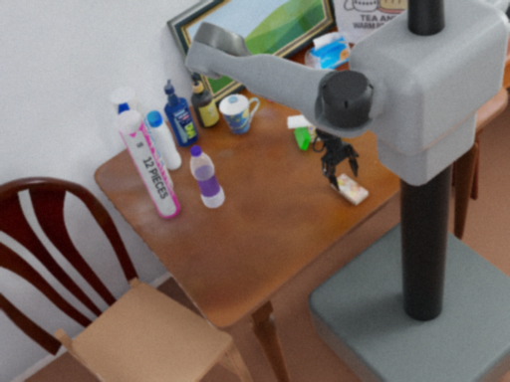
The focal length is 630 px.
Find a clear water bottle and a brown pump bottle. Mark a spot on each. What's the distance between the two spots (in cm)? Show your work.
Clear water bottle: at (205, 174), depth ≈ 177.3 cm
Brown pump bottle: at (210, 118), depth ≈ 207.9 cm
Gap across the image ≈ 19.1 cm
Depth gap = 207.9 - 177.3 = 30.6 cm
Straight-line distance = √(gap across the image² + depth gap²) = √(19.1² + 30.6²) = 36.1 cm
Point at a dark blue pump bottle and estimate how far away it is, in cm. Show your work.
Pixel: (184, 138)
Opposite edges: (166, 117), (189, 109)
Span in pixels = √((189 - 166)² + (117 - 109)²) = 24 px
Physical span ≈ 7.6 cm
Distance from the camera = focal length × physical span / span in pixels = 630 × 7.6 / 24 = 199.5 cm
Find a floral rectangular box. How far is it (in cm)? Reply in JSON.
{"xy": [343, 182], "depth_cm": 183.7}
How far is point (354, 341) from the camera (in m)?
2.071
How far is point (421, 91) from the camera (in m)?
1.202
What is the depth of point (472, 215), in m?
2.592
